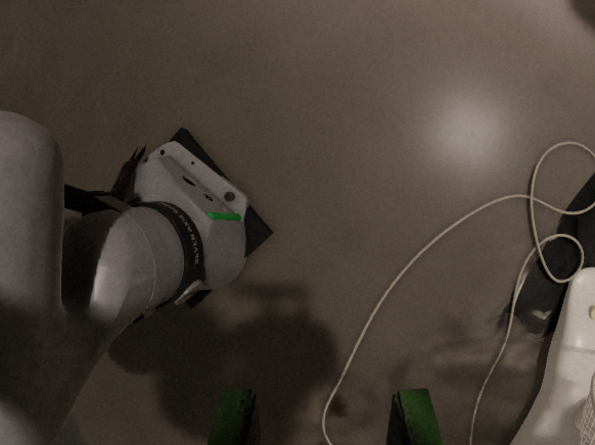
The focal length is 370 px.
forward gap from fingertips along the tool axis to pixel <29, 396>	65 millimetres
required lateral move for pixel <29, 396>	Left
pixel <117, 247> sideways distance from gripper	172 millimetres to the left
gripper advance to level with pixel <117, 247>	194 millimetres
EE-frame vertical error pixel <29, 396>	83 millimetres down
